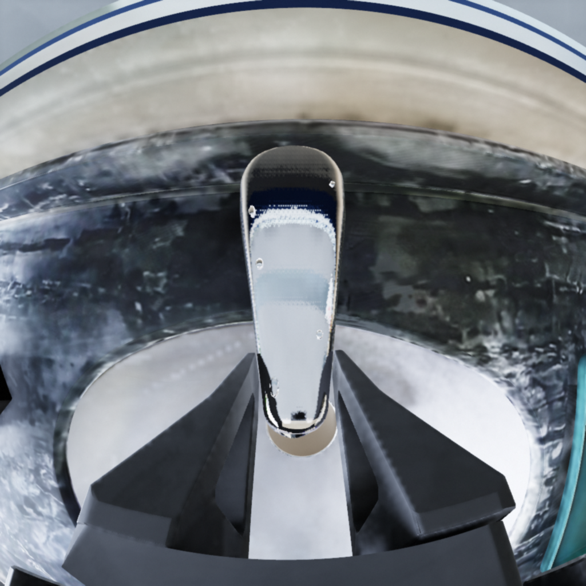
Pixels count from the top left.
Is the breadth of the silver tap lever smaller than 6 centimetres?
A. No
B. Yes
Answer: B. Yes
